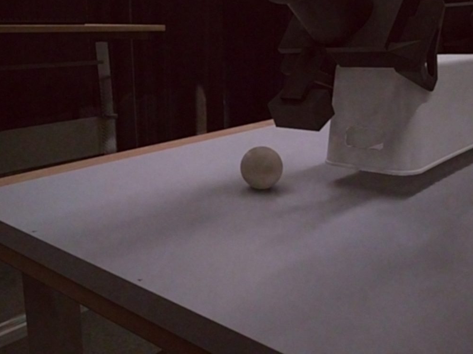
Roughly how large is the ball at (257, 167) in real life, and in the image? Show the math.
Real size ≈ 3.9 cm
Edge pixels: (240, 167), (283, 167)
Size in pixels = 283 − 240 = 43 px
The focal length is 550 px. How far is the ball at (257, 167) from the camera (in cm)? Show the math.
Distance from the camera = focal length × real size ÷ size in pixels = 550 × 3.9 ÷ 43 = 49.9 cm
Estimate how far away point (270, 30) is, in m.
2.258
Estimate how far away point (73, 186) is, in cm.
52.5
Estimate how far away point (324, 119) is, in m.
0.419
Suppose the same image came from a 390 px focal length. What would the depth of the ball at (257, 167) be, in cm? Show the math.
Distance from the camera = focal length × real size ÷ size in pixels = 390 × 3.9 ÷ 43 = 35.4 cm
